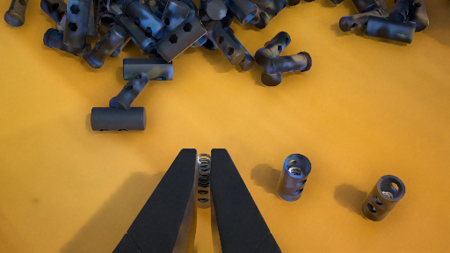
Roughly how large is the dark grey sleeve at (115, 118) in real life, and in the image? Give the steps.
Real span ≈ 1.9 cm
Edges: (90, 118), (146, 118)
Span in pixels = 146 - 90 = 56 px
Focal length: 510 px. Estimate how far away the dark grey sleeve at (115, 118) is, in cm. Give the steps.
Distance from the camera = focal length × real span / span in pixels = 510 × 1.9 / 56 = 17.3 cm
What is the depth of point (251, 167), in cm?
17.4
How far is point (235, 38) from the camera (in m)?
0.20
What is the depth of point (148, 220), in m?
0.11
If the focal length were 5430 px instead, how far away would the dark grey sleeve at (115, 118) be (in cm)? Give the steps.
Distance from the camera = focal length × real span / span in pixels = 5430 × 1.9 / 56 = 184.2 cm
